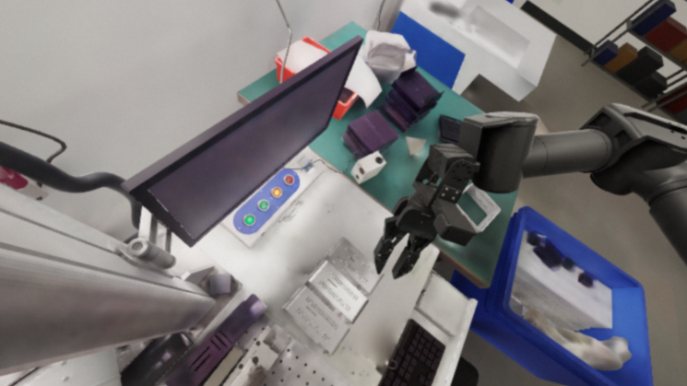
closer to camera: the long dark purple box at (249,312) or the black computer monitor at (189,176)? black computer monitor
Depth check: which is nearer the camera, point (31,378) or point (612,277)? point (31,378)
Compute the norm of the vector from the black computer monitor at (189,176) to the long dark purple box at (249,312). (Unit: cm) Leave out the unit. 37.4
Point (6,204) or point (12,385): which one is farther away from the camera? point (12,385)
